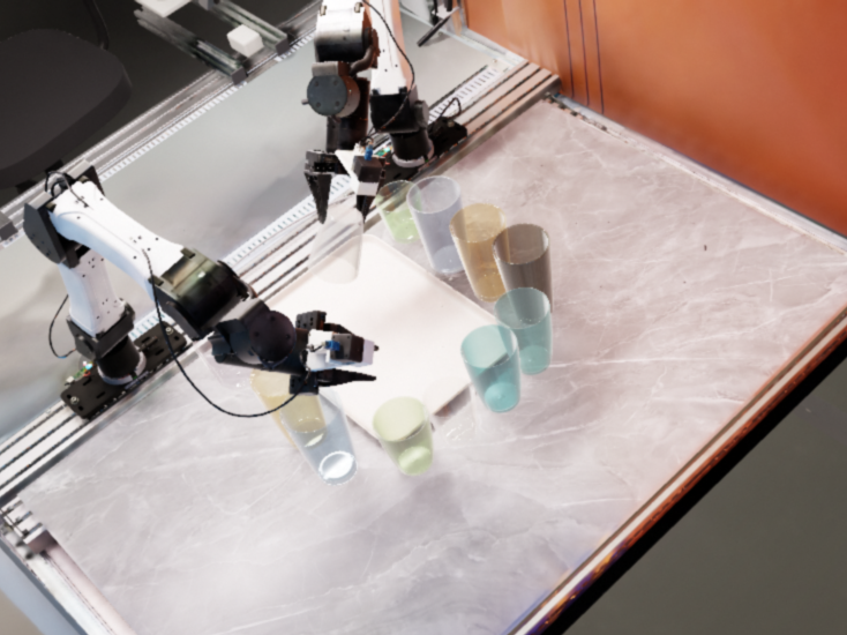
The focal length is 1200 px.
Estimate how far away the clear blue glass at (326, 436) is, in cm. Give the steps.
Physical size ≈ 7.3 cm
Edges: (297, 447), (349, 429)
Apparent size = √((349 - 297)² + (447 - 429)²) = 55 px
Distance = focal length · physical size / apparent size = 1200 · 7.3 / 55 = 159.3 cm
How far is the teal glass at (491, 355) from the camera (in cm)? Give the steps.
Physical size ≈ 12.5 cm
Edges: (482, 326), (509, 409)
Apparent size = √((509 - 482)² + (409 - 326)²) = 87 px
Distance = focal length · physical size / apparent size = 1200 · 12.5 / 87 = 172.4 cm
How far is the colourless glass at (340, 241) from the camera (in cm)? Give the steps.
Physical size ≈ 11.6 cm
Edges: (328, 282), (351, 206)
Apparent size = √((351 - 328)² + (282 - 206)²) = 79 px
Distance = focal length · physical size / apparent size = 1200 · 11.6 / 79 = 176.2 cm
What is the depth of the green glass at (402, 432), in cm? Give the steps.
Physical size ≈ 11.3 cm
Edges: (394, 397), (414, 475)
Apparent size = √((414 - 394)² + (475 - 397)²) = 81 px
Distance = focal length · physical size / apparent size = 1200 · 11.3 / 81 = 167.4 cm
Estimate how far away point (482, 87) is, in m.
2.171
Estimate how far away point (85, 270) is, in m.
1.585
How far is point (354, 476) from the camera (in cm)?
168.6
